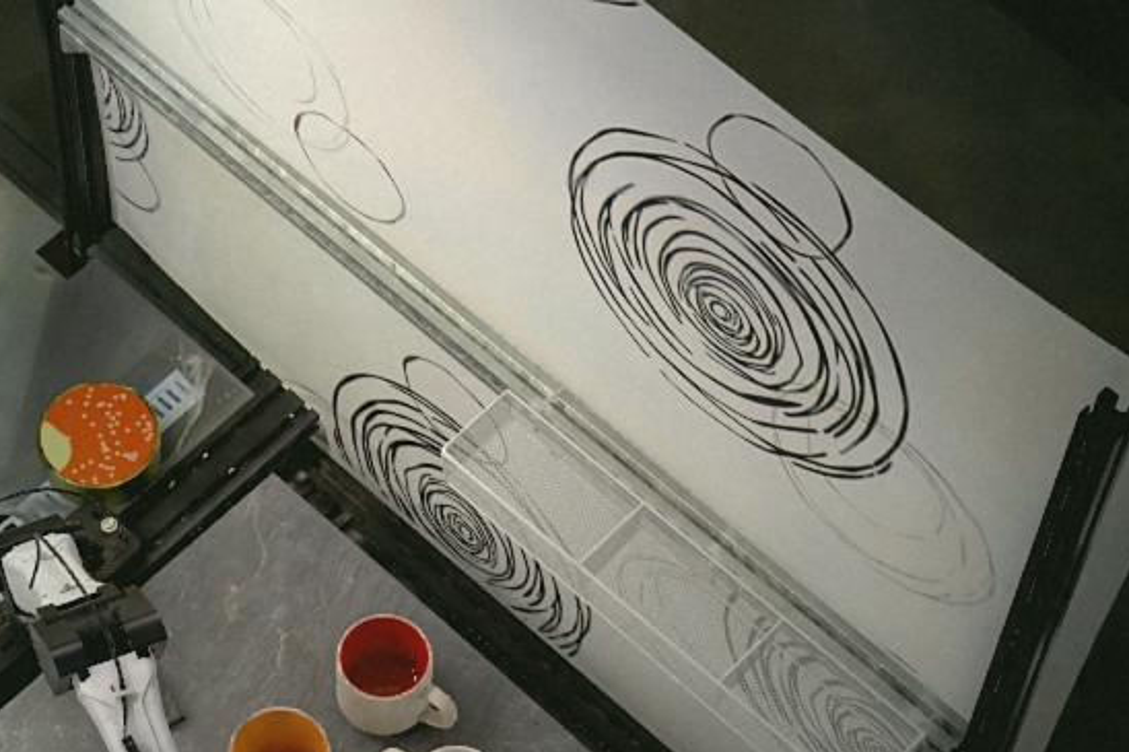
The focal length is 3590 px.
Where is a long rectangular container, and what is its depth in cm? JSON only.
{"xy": [672, 575], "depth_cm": 286.3}
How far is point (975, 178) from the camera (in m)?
2.578
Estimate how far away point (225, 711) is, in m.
3.190
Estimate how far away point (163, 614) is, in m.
3.235
